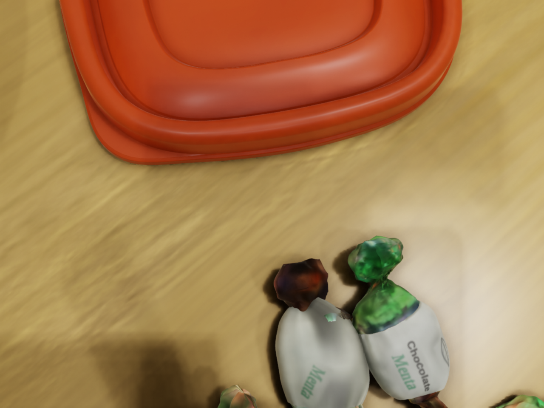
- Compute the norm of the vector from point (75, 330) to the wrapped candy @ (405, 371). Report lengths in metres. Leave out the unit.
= 0.084
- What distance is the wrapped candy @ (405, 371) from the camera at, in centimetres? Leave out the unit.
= 14.8
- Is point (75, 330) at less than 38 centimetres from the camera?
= Yes
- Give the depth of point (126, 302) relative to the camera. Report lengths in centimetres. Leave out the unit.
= 16.4
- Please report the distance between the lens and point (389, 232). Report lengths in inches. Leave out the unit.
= 6.8
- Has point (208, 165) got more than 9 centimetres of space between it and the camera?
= Yes
